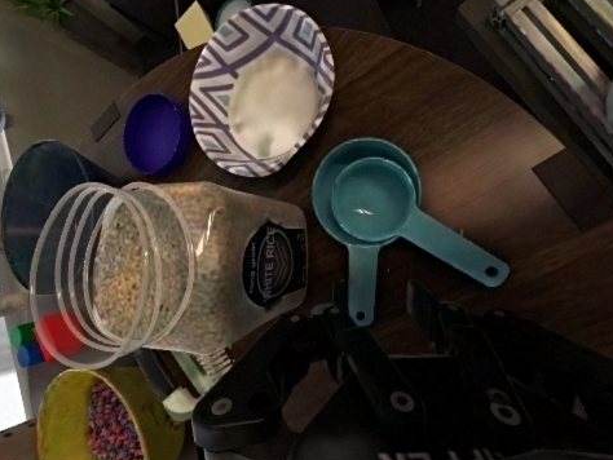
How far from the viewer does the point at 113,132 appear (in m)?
0.371

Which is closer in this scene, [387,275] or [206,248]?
[206,248]

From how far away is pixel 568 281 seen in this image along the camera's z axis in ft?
0.534

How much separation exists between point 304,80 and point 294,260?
0.175 meters

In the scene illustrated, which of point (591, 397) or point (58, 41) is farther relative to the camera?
point (58, 41)

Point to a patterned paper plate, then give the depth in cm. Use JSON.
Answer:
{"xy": [248, 127], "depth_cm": 27.9}

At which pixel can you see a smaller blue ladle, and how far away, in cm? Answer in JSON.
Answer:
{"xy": [387, 207], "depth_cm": 20.9}

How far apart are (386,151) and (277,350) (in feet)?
0.532

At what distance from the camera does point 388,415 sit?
58mm

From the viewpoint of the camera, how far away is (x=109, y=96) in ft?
4.444

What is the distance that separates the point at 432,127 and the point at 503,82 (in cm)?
128.4

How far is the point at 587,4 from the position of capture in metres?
0.313

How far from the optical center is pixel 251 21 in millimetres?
247

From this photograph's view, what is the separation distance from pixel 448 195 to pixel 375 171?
0.063 metres

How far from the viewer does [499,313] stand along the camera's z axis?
0.105 meters

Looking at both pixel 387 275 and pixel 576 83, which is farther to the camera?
pixel 576 83

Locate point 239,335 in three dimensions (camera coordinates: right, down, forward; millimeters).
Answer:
(-38, 64, 155)

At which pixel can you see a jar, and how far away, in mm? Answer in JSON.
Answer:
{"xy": [66, 277], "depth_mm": 159}

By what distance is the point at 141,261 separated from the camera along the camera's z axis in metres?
0.161

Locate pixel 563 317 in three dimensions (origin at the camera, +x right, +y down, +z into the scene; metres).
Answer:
(0.186, 0.063, 0.163)
